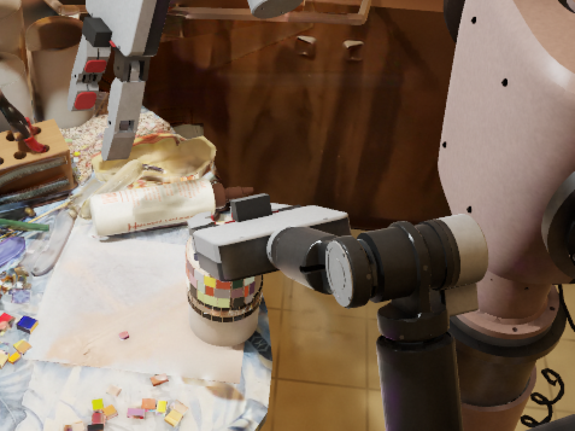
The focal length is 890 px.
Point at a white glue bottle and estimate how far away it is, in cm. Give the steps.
Position in the image: (146, 207)
Edges: (91, 216), (214, 197)
Size in the image = √((214 − 91)² + (216 − 197)²) = 124 px
Physical size ≈ 18.8 cm
Depth = focal length × physical size / size in the image = 890 × 18.8 / 124 = 134.9 cm
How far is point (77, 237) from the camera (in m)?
1.37
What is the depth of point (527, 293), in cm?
100.0
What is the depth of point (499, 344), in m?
1.04
